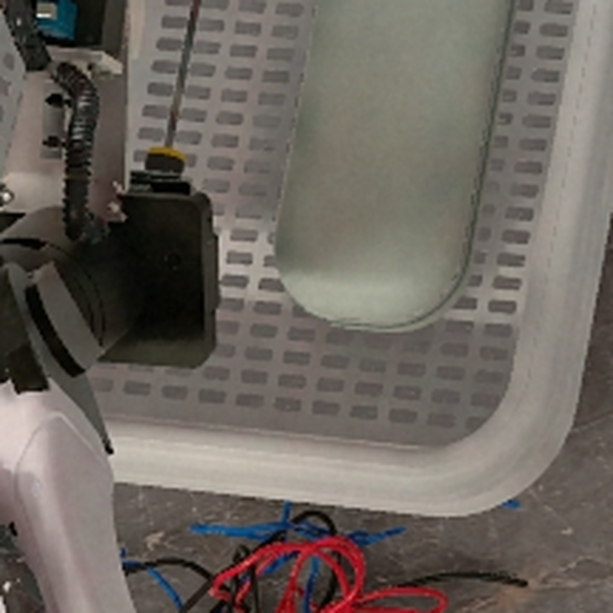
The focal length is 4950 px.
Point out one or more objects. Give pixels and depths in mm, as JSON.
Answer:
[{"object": "pale green case", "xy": [367, 174], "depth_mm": 1909}, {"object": "red cable", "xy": [330, 543], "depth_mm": 1908}, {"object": "white plastic basket", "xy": [288, 444], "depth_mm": 1823}]

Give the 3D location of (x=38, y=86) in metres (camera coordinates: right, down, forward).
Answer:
(-0.099, -0.081, 1.829)

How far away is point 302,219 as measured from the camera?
191.1 cm

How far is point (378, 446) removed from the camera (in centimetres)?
181.5

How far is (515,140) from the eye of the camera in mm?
1943

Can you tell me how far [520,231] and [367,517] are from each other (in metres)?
0.128

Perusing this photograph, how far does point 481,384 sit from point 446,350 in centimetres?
3.0

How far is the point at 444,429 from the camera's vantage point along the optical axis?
1.914 meters

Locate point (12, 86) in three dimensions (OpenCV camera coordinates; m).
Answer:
(-0.115, -0.086, 1.941)

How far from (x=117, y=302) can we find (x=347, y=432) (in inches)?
6.40

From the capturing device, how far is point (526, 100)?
1947mm

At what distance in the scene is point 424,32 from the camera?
192.0 centimetres

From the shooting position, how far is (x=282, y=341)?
1.946m

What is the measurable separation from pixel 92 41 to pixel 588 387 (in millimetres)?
267

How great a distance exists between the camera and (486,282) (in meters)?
1.928
